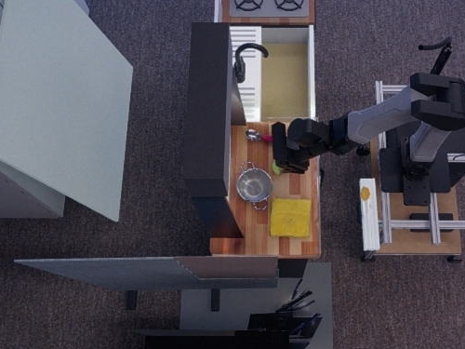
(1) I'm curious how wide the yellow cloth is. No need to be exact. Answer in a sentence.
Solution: For the yellow cloth, the width is 0.1 m.
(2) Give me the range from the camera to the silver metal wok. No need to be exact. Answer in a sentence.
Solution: The range from the camera to the silver metal wok is 1.5 m.
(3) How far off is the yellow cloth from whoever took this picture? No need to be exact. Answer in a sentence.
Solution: Looking through the camera, the yellow cloth is about 1.4 m away.
